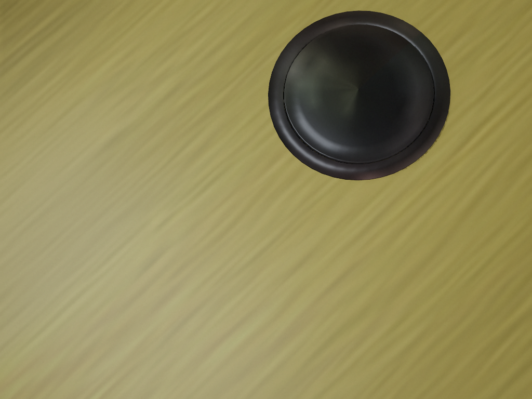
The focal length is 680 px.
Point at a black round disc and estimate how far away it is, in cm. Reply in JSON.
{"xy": [322, 101], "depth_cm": 22.6}
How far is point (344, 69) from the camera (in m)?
0.23
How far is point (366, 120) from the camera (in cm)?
22.3
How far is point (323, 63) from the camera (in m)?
0.23
